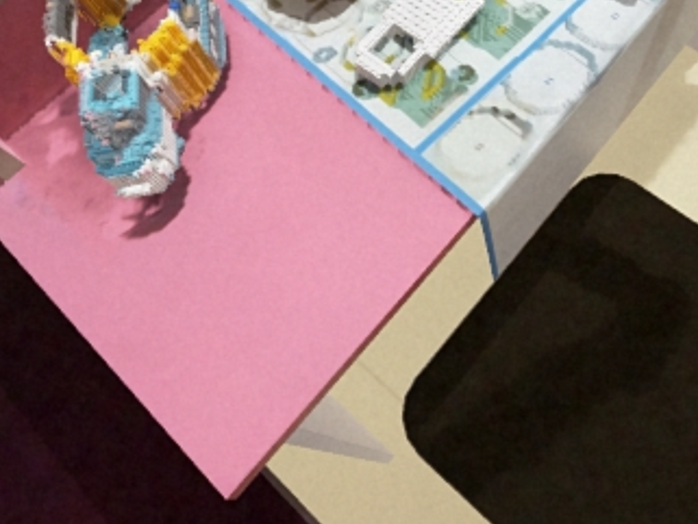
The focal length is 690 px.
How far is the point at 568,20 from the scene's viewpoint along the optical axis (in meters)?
0.521

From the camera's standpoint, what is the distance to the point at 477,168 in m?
0.501

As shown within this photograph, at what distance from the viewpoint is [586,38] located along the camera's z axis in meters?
0.512

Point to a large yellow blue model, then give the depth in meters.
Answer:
(138, 144), 0.497 meters

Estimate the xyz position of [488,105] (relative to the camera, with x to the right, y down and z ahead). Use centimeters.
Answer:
(10.9, -12.6, 51.4)

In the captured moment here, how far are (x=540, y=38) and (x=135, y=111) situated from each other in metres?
0.311

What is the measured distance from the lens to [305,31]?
0.570 m

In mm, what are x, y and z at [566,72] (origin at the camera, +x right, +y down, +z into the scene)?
(171, -152, 507)

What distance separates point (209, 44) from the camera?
0.550 meters

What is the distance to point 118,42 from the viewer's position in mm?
594

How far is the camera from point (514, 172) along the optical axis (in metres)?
0.495

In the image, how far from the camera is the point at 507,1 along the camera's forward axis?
0.539 metres
